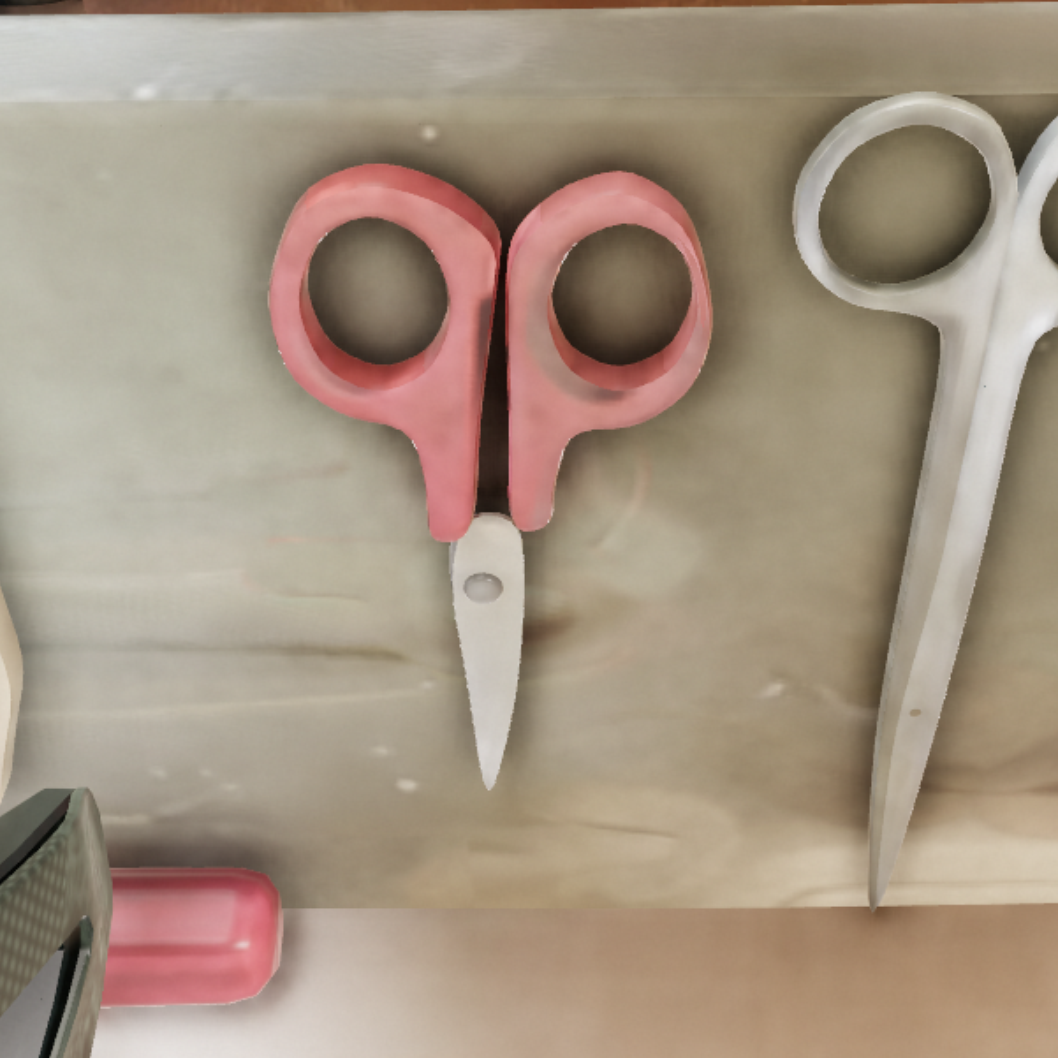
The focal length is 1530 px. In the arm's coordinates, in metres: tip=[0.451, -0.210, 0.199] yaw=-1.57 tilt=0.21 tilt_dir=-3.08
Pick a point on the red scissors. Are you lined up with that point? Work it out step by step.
Red scissors: pixel (426, 407)
Where the gripper would land: (608, 261)
Error right in the image ≈ -0.026 m
Error up in the image ≈ -0.019 m
Image right, in the arm's axes = (cos(yaw), sin(yaw)) = (cos(-1.57), sin(-1.57)) = (0.001, -1.000)
Image up, in the arm's axes = (-sin(yaw), cos(yaw)) = (1.000, 0.001)
Move = error right · image right + error up · image up = -0.026 · (0.001, -1.000) + (-0.019) · (1.000, 0.001) = (-0.019, 0.026) m
Target = tip + move = (0.451, -0.210) + (-0.019, 0.026) = (0.432, -0.184) m
Length of the move = √((-0.019)² + 0.026²) = 0.032 m
Lined up (within 0.02 m)? 0.032 ≥ 0.02, so no
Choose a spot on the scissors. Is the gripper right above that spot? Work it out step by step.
Scissors: pixel (1013, 298)
Where the gripper would land: (608, 261)
Error right in the image ≈ 0.057 m
Error up in the image ≈ -0.003 m
Image right, in the arm's axes = (cos(yaw), sin(yaw)) = (cos(-1.57), sin(-1.57)) = (0.001, -1.000)
Image up, in the arm's axes = (-sin(yaw), cos(yaw)) = (1.000, 0.001)
Move = error right · image right + error up · image up = 0.057 · (0.001, -1.000) + (-0.003) · (1.000, 0.001) = (-0.003, -0.057) m
Target = tip + move = (0.451, -0.210) + (-0.003, -0.057) = (0.448, -0.267) m
Length of the move = √((-0.003)² + (-0.057)²) = 0.057 m
Lined up (within 0.02 m)? 0.057 ≥ 0.02, so no
